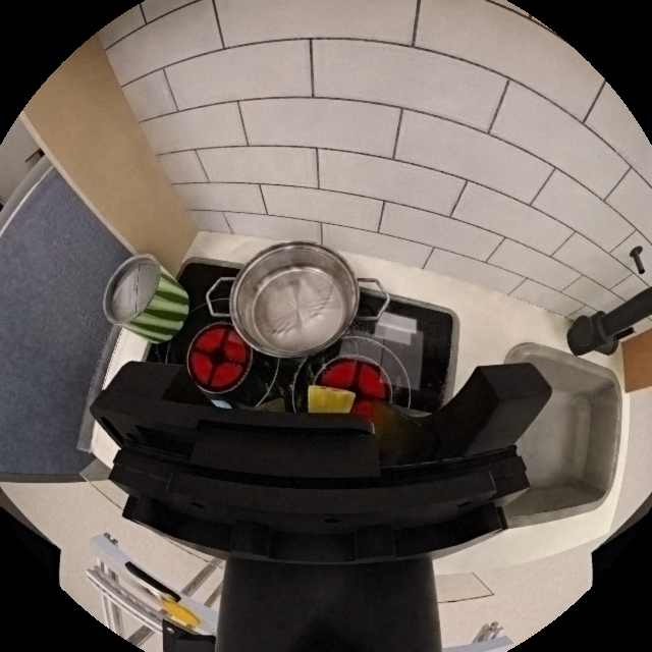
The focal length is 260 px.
Find the distance between the silver metal pot and the camera. (Unit: mm)
224
Could you tell me the width of the silver metal pot in mm?
99
